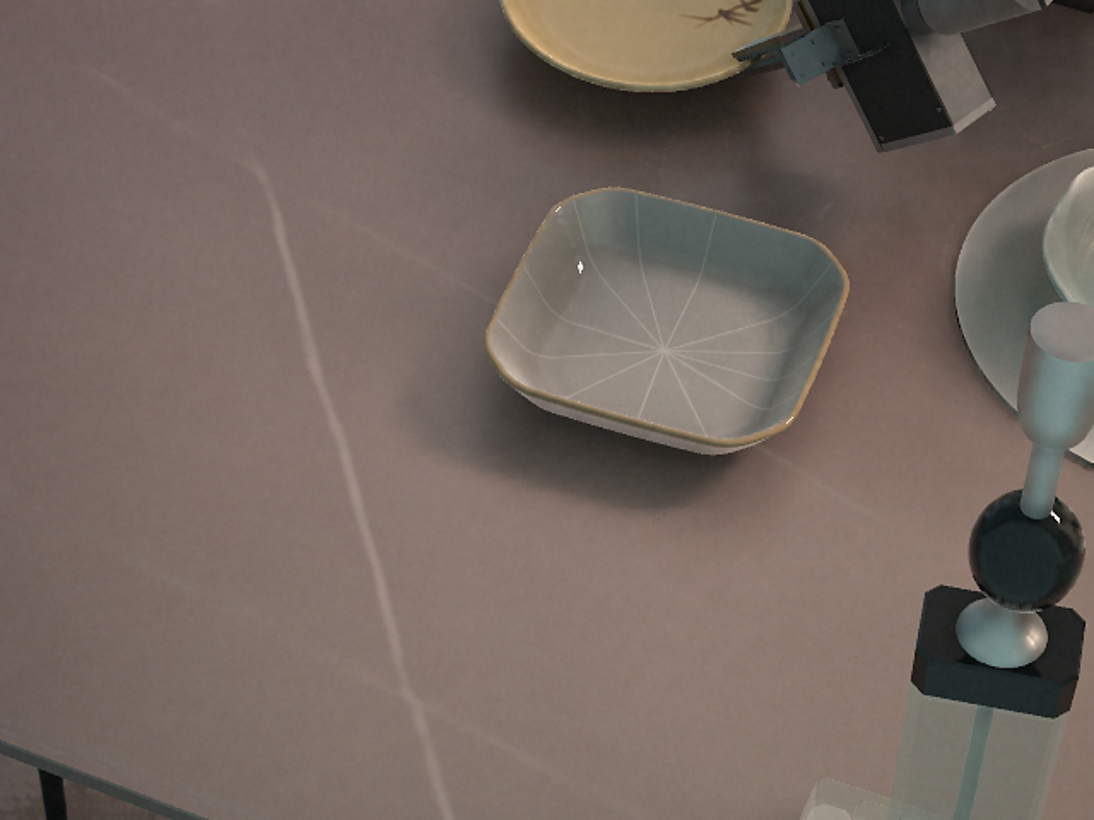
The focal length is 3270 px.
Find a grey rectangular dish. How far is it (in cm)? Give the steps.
Position in the image: (679, 301)
Opposite edges: (513, 276), (820, 364)
Size in pixels = √((820 - 513)² + (364 - 276)²) = 319 px
Physical size ≈ 20.0 cm
Distance from the camera = focal length × physical size / size in pixels = 3270 × 20.0 / 319 = 205.0 cm
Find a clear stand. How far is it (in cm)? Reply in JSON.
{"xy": [1028, 668], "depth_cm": 155.6}
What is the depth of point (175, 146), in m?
2.18
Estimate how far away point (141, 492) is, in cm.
195.4
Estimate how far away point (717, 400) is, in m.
2.02
